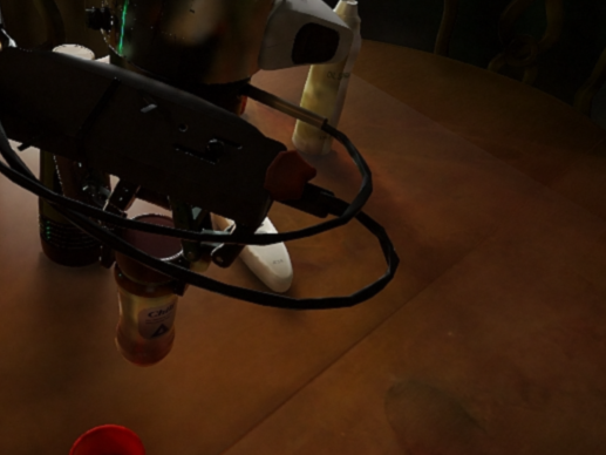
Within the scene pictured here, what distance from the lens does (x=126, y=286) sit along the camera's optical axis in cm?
42.4

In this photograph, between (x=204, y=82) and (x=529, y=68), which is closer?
(x=204, y=82)

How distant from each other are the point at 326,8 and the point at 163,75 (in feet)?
0.35

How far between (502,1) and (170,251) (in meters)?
1.52

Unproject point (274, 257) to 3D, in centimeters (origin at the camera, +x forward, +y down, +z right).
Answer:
(63.9, 3.0, -2.9)

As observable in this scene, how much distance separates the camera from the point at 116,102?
266mm

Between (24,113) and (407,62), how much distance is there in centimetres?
97.2

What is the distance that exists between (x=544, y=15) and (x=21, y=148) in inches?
67.60

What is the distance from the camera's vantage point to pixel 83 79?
0.882ft

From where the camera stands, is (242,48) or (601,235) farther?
(601,235)

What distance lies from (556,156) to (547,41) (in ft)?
2.14

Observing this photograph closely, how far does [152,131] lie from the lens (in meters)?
0.26

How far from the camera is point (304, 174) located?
26.5cm

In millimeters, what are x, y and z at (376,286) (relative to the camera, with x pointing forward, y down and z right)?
(226, 21, 26)

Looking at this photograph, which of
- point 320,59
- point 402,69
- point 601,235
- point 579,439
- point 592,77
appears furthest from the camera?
point 592,77

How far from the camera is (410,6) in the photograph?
5.460 ft

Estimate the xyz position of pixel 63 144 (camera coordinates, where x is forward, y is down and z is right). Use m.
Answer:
(0.262, -0.035, -0.101)

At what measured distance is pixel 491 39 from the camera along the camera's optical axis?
5.670 ft

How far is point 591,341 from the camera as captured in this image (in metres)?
0.68

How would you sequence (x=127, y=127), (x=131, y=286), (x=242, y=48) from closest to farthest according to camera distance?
(x=127, y=127), (x=242, y=48), (x=131, y=286)

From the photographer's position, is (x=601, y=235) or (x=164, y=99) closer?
(x=164, y=99)

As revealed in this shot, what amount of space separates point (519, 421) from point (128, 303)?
37.2cm

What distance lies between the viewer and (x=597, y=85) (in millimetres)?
1528
